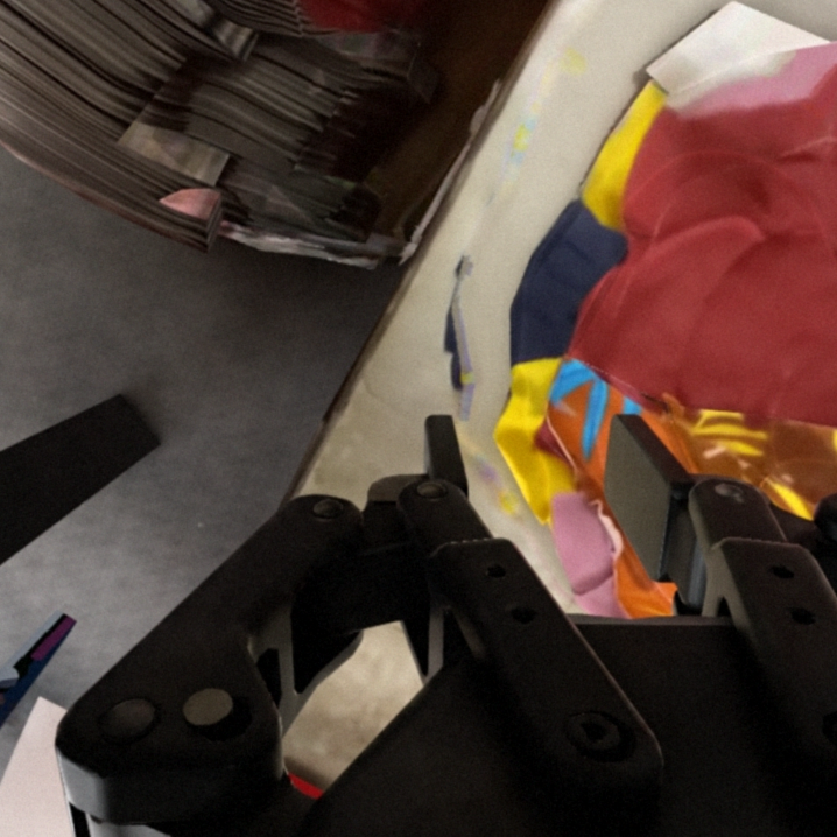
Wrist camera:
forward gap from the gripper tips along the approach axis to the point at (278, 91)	13.7 in
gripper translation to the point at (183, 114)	left 6.8 in, up 3.1 in, forward 13.5 in
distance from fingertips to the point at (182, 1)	14.3 in
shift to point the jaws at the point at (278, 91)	left 4.3 in, up 3.7 in
